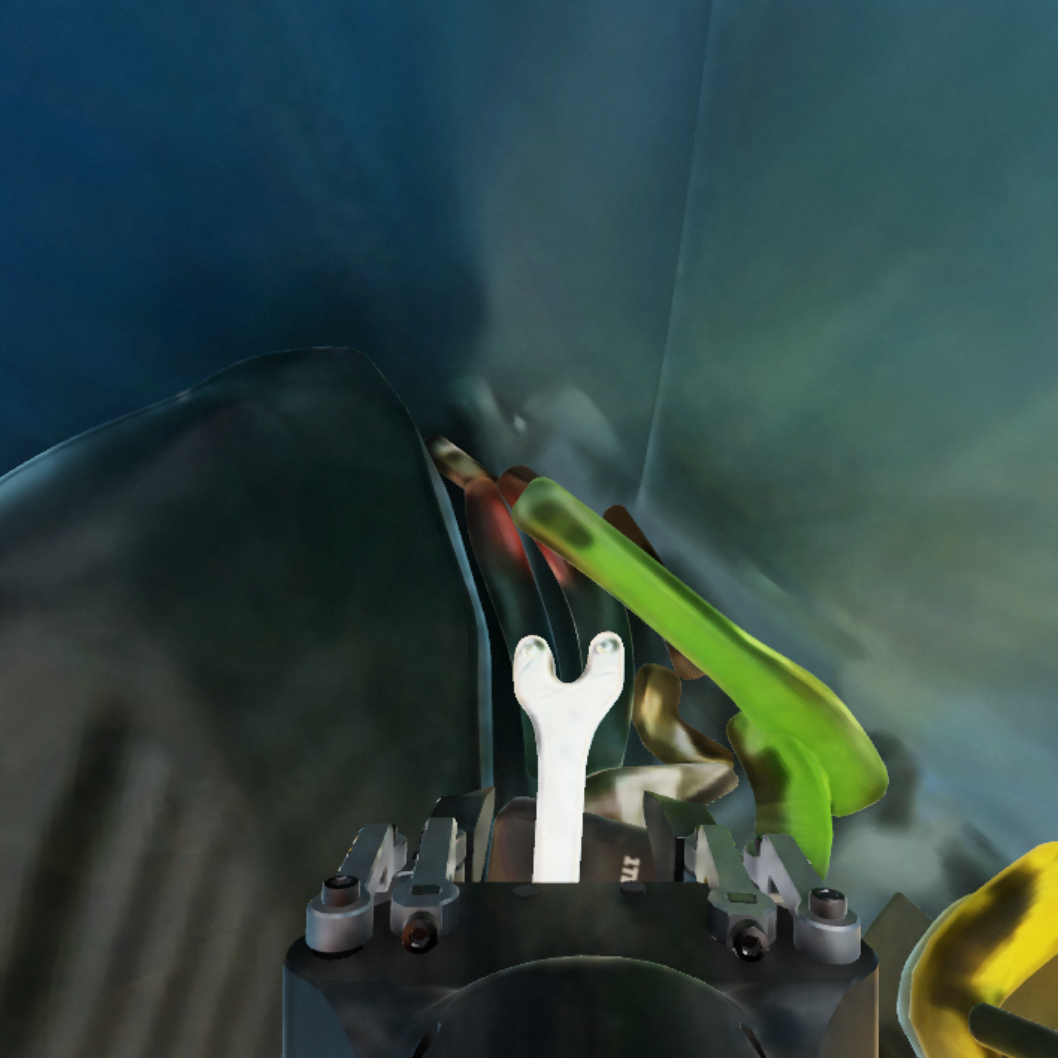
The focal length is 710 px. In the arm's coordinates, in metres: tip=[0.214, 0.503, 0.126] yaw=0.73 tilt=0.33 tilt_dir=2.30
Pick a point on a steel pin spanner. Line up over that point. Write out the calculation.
Steel pin spanner: at (585, 707)
Going straight down, the gripper lands at: (566, 801)
Gap right in the picture ≈ 0.007 m
Gap up in the picture ≈ 0.037 m
Picture right, in the arm's axes = (cos(yaw), sin(yaw)) = (cos(0.73), sin(0.73)) = (0.745, 0.667)
Picture up, in the arm's axes = (-sin(yaw), cos(yaw)) = (-0.667, 0.745)
Move = gap right × picture right + gap up × picture up = 0.007 × (0.745, 0.667) + 0.037 × (-0.667, 0.745) = (-0.019, 0.032) m
Target = tip + move = (0.214, 0.503) + (-0.019, 0.032) = (0.195, 0.535) m
Length of the move = √((-0.019)² + 0.032²) = 0.037 m
Lined up already (within 0.02 m)? 0.037 ≥ 0.02, so no
